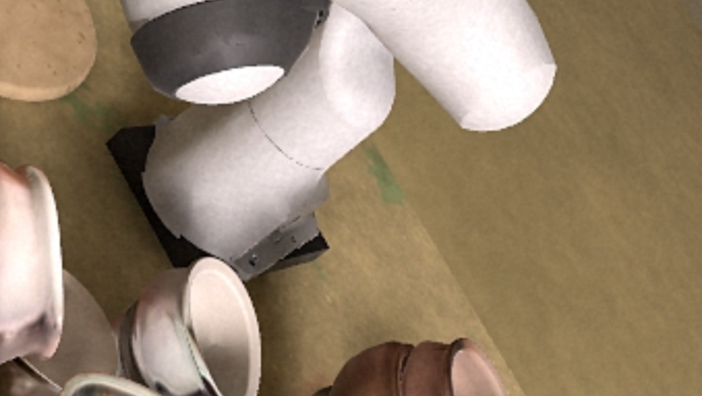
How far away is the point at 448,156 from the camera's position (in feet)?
5.467

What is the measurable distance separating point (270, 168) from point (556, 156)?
0.921 metres

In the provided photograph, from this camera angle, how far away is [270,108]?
1072 mm

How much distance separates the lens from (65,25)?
1.207 m

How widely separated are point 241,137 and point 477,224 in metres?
0.595

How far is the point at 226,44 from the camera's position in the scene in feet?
2.274

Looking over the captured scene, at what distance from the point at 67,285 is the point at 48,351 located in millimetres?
150

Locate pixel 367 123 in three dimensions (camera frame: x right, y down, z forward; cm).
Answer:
(1.5, -6.6, 106.8)

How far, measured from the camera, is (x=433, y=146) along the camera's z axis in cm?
165.3

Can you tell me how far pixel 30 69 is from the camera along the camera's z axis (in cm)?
114.0

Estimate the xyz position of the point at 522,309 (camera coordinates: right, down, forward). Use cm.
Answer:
(22.6, 14.7, 157.7)

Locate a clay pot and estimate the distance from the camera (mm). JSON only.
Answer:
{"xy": [9, 243], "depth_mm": 727}

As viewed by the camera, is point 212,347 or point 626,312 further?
point 626,312

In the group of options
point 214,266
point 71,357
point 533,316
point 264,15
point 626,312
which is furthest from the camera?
point 626,312

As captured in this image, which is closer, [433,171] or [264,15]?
[264,15]

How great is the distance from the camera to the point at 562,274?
5.617 feet

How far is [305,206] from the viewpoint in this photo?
117.3cm

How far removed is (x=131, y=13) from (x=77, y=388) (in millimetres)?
233
